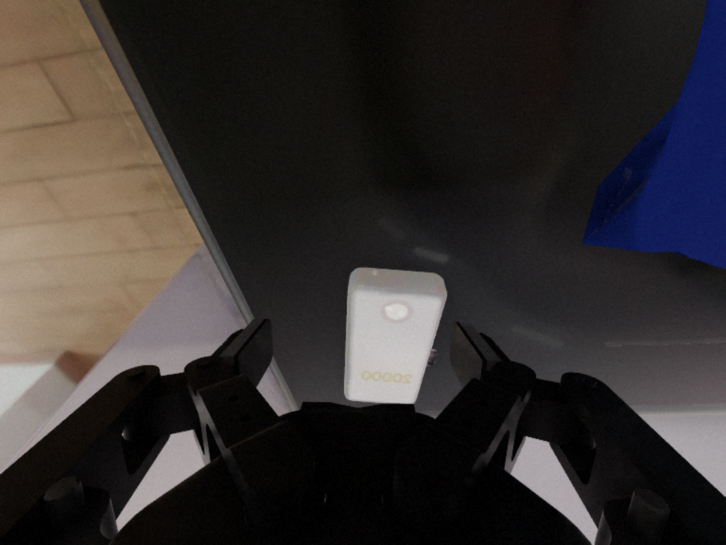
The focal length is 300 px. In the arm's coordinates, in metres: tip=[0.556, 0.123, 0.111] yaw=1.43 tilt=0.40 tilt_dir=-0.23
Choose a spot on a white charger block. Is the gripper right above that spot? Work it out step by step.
White charger block: pixel (402, 333)
Spot straight below the gripper: (368, 241)
Offset right in the picture ≈ 0.029 m
Offset up in the picture ≈ -0.069 m
Picture right, in the arm's axes = (cos(yaw), sin(yaw)) = (cos(1.43), sin(1.43)) = (0.140, 0.990)
Picture up, in the arm's axes = (-sin(yaw), cos(yaw)) = (-0.990, 0.140)
Move = offset right * picture right + offset up * picture up = 0.029 * (0.140, 0.990) + (-0.069) * (-0.990, 0.140) = (0.072, 0.019) m
New position = tip + move = (0.556, 0.123) + (0.072, 0.019) = (0.628, 0.142) m
Distance to move = sqrt(0.072^2 + 0.019^2) = 0.074 m
Lined up (within 0.02 m)? 0.074 >= 0.02, so no
